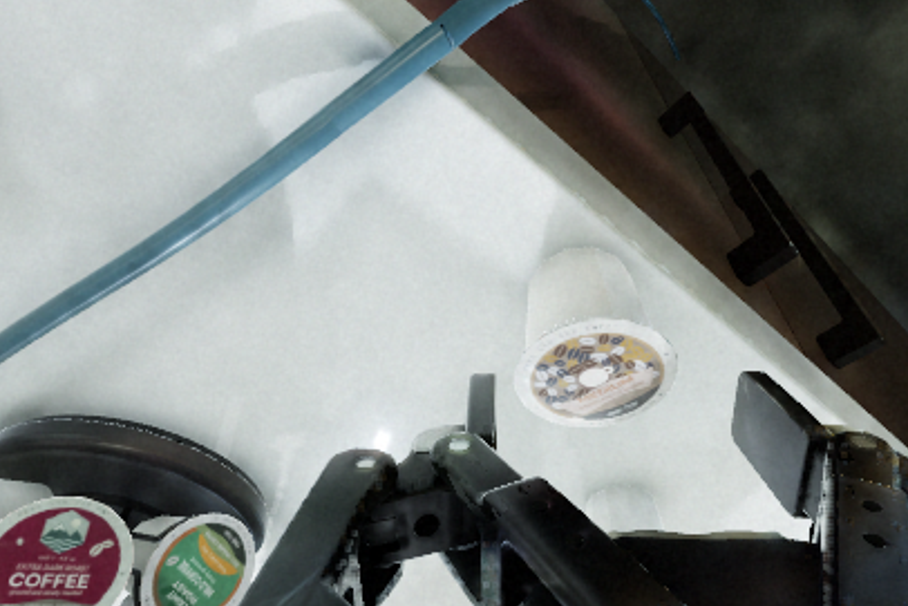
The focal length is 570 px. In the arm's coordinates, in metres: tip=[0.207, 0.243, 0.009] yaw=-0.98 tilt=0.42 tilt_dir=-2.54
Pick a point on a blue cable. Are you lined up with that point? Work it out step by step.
Blue cable: at (106, 276)
Going straight down, the gripper lands at: (604, 371)
Gap right in the image ≈ -0.151 m
Gap up in the image ≈ 0.026 m
Image right, in the arm's axes = (cos(yaw), sin(yaw)) = (cos(-0.98), sin(-0.98)) = (0.557, -0.830)
Image up, in the arm's axes = (-sin(yaw), cos(yaw)) = (0.830, 0.557)
Move = gap right · image right + gap up · image up = -0.151 · (0.557, -0.830) + 0.026 · (0.830, 0.557) = (-0.063, 0.140) m
Target = tip + move = (0.207, 0.243) + (-0.063, 0.140) = (0.144, 0.383) m
Distance to move = √((-0.063)² + 0.140²) = 0.154 m
Lined up (within 0.02 m)? 0.154 ≥ 0.02, so no
